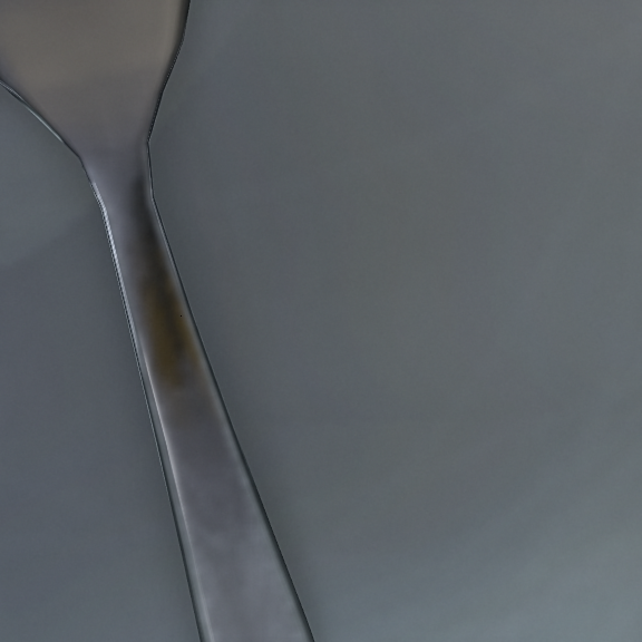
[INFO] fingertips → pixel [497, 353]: 5.6 centimetres
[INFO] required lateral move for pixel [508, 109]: Right
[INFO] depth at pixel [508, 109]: 13.0 centimetres
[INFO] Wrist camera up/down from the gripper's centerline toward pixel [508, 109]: Up
